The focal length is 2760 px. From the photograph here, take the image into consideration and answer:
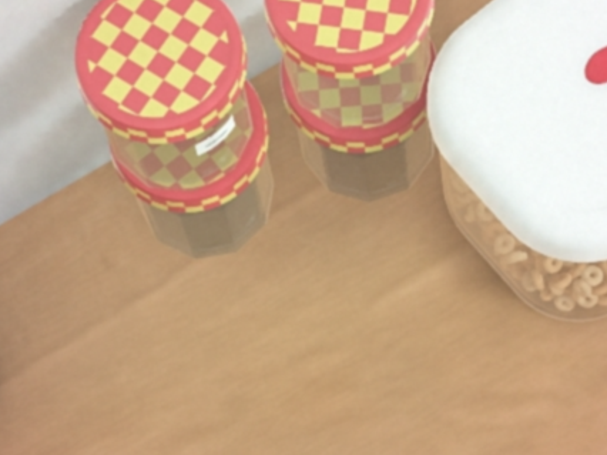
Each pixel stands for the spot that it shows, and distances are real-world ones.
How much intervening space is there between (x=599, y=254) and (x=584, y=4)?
0.393 ft

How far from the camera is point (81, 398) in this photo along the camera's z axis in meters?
1.41

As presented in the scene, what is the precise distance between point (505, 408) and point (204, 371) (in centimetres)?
15.4

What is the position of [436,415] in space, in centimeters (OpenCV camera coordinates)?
(6.7, 9.5, 139.0)

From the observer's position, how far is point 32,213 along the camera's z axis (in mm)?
1441

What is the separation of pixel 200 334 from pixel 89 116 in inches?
4.96

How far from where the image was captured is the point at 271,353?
1407mm

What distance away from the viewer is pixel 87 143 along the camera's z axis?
1413 mm

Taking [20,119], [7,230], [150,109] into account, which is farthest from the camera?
[7,230]

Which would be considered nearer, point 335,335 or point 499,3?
point 499,3

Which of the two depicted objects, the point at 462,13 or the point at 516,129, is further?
the point at 462,13

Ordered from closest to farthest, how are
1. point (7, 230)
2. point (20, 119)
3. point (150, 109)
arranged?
1. point (150, 109)
2. point (20, 119)
3. point (7, 230)

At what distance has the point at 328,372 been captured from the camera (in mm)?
1401

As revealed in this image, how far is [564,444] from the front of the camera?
4.528ft

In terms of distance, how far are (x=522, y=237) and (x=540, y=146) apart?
0.04 metres

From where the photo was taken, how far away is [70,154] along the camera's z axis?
4.638 ft

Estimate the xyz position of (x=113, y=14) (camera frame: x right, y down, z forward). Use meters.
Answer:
(-0.086, -0.096, 1.256)

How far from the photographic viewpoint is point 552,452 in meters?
1.38

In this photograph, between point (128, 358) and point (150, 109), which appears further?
point (128, 358)

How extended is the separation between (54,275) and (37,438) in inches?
3.41

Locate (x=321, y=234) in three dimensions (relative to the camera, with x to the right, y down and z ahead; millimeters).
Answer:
(9, 4, 1426)

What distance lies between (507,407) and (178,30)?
27.6 centimetres

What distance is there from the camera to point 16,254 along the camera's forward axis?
4.705ft
